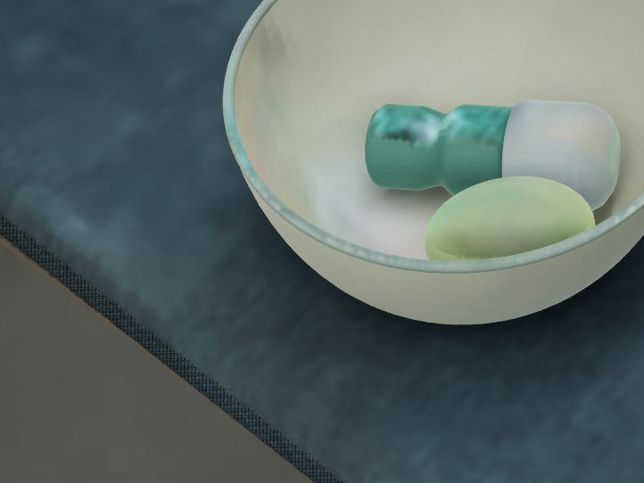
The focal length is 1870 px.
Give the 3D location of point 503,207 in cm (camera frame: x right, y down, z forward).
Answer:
(4.2, -0.8, 43.7)

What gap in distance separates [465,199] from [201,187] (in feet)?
0.290

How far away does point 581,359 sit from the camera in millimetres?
458

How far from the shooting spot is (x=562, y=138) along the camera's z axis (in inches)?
17.98

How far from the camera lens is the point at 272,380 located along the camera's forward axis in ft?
1.522

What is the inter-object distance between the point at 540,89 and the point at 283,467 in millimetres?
843

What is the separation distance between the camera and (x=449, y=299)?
0.425m

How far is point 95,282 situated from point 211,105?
6.2cm

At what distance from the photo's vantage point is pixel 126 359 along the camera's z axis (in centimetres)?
138.3

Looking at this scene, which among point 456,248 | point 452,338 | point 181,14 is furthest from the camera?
point 181,14

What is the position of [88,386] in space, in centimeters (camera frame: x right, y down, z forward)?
(-17.1, 10.6, 137.1)

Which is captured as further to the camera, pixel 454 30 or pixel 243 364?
pixel 454 30

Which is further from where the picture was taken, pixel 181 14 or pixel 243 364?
pixel 181 14

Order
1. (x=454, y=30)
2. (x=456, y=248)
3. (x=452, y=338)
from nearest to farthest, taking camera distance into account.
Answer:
(x=456, y=248) → (x=452, y=338) → (x=454, y=30)

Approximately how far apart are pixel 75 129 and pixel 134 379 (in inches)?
33.98

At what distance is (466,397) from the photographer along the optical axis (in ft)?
1.492

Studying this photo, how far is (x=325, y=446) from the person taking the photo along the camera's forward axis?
454mm

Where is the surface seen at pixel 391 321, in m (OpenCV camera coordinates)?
(0.017, 0.020, 0.471)

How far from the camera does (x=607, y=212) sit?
1.556 feet

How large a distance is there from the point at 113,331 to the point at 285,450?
938mm

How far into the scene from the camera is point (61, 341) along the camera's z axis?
1398 mm

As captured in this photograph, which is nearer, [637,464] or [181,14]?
[637,464]

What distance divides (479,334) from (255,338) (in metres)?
0.056
